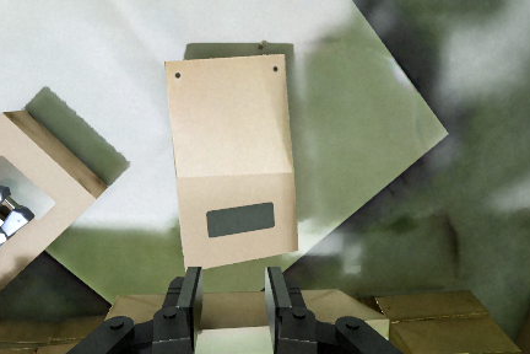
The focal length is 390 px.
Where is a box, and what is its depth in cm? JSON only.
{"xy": [438, 309], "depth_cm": 48.5}
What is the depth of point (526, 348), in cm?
58.1
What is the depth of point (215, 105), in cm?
42.8
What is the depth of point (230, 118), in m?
0.43
